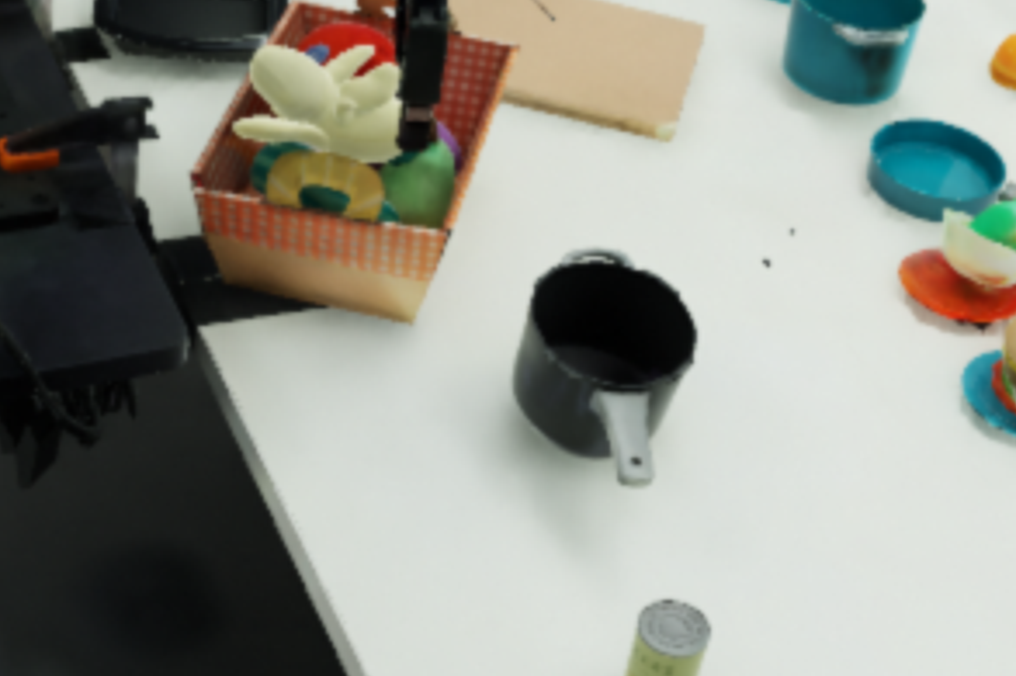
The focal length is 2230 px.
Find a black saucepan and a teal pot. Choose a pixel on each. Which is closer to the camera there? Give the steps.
Black saucepan: pixel (601, 331), depth ≈ 154.6 cm
Teal pot: pixel (851, 60), depth ≈ 186.9 cm
Compare the depths: 154.6 < 186.9
Closer: black saucepan
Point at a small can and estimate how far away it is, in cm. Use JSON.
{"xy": [677, 632], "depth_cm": 128.3}
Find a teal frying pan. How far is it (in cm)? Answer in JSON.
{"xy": [903, 154], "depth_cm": 185.2}
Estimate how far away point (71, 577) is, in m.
2.350
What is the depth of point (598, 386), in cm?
142.8
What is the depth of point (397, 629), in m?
1.333
